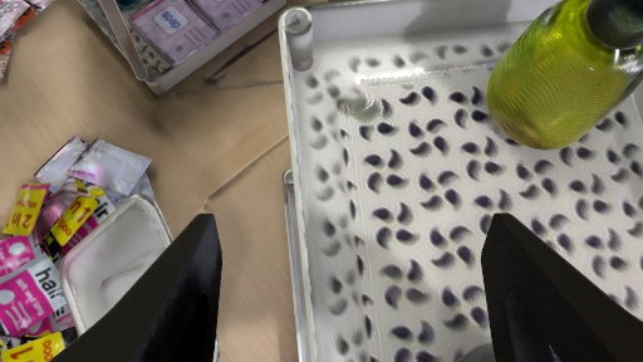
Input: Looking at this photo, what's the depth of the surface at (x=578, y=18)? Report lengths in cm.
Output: Approximately 18.7cm.
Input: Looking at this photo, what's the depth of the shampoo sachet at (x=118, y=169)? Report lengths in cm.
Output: Approximately 45.5cm.
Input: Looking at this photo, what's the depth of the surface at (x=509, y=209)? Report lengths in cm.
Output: Approximately 23.4cm.
